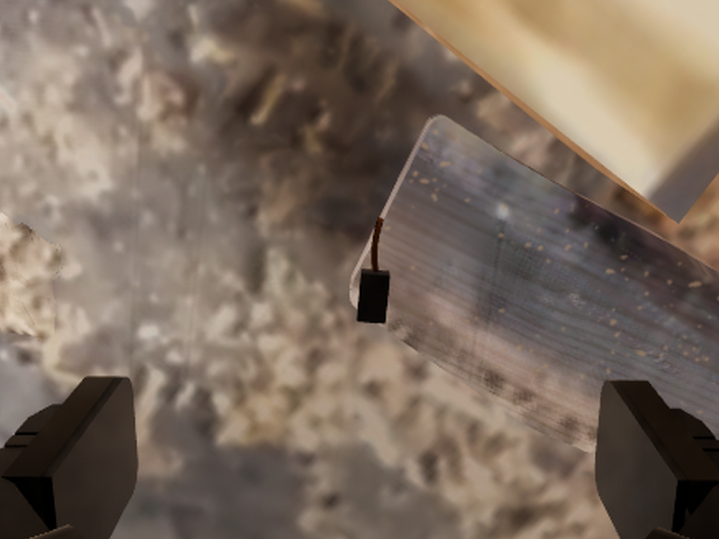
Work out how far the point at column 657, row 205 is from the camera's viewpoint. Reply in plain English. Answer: Along the camera's viewing axis, the point at column 657, row 205 is 6.6 in out.
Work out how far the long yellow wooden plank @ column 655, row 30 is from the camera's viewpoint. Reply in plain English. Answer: Along the camera's viewing axis, the long yellow wooden plank @ column 655, row 30 is 6.2 in out.
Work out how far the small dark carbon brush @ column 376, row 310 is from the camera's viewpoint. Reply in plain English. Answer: Along the camera's viewing axis, the small dark carbon brush @ column 376, row 310 is 9.0 in out.
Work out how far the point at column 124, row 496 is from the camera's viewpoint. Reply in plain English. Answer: Along the camera's viewing axis, the point at column 124, row 496 is 5.7 in out.
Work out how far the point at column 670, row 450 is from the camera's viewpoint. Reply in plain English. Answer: Along the camera's viewing axis, the point at column 670, row 450 is 4.6 in out.
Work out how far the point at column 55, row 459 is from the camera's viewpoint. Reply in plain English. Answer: Along the camera's viewing axis, the point at column 55, row 459 is 4.6 in out.
